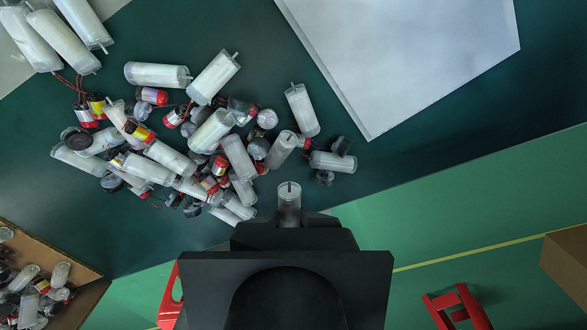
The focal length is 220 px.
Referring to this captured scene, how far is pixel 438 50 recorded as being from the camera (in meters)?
0.20

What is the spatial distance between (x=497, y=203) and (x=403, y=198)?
0.57 m

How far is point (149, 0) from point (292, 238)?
0.729ft

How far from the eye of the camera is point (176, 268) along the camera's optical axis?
4.756ft

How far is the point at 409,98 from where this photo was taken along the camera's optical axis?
22.1 cm

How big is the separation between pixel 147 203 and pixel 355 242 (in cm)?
30.9

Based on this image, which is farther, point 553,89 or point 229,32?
point 553,89

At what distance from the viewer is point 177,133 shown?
9.83 inches

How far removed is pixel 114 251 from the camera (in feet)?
1.23

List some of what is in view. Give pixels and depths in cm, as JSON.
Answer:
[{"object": "long white sheet", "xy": [515, 37], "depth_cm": 19.2}, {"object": "translucent tube", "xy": [240, 156], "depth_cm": 22.6}]

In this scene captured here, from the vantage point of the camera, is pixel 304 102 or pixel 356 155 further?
pixel 356 155

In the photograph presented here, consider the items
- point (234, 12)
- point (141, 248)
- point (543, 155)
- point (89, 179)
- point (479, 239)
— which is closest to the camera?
point (234, 12)

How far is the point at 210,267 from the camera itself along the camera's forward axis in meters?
0.10

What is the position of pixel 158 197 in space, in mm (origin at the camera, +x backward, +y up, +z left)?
(-304, -45, 187)

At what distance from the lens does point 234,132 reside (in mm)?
248

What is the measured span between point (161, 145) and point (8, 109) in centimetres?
17.2

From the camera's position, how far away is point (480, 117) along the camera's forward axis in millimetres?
236

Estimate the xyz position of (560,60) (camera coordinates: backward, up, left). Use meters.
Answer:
(-0.204, 0.097, -0.248)
